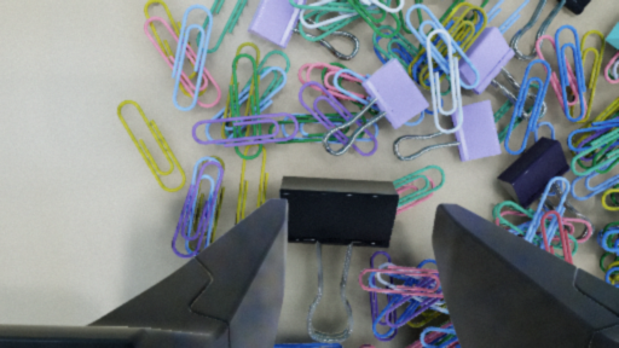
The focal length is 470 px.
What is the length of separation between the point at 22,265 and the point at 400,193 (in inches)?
4.36

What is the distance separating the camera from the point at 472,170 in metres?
0.145

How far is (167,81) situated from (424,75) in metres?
0.073

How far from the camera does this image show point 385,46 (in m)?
0.139

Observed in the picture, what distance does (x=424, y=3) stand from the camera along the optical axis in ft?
0.455

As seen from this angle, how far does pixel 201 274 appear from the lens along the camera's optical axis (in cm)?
6.6

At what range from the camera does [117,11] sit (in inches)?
5.08

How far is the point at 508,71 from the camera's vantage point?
5.45 inches

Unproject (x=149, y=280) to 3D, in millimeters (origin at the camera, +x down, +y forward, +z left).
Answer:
(31, 137, 47)

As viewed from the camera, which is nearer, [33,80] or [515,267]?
[515,267]

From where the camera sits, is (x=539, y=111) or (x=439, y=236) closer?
(x=439, y=236)

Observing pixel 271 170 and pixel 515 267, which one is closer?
pixel 515 267

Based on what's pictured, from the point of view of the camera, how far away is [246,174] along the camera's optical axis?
13.7 cm

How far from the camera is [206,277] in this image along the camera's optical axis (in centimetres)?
6.6

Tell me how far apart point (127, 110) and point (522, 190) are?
0.117m

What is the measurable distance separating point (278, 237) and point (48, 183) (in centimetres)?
8.2

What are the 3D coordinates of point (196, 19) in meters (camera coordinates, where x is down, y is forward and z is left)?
(-0.043, 0.132, 0.032)
